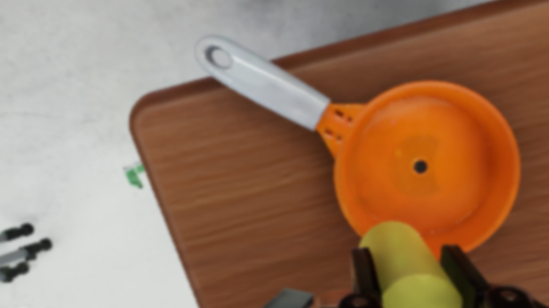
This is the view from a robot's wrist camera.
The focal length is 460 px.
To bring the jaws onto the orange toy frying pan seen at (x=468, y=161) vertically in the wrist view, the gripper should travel 0.9 inches up.
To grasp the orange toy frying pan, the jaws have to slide right.
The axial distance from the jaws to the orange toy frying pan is 3.2 inches.
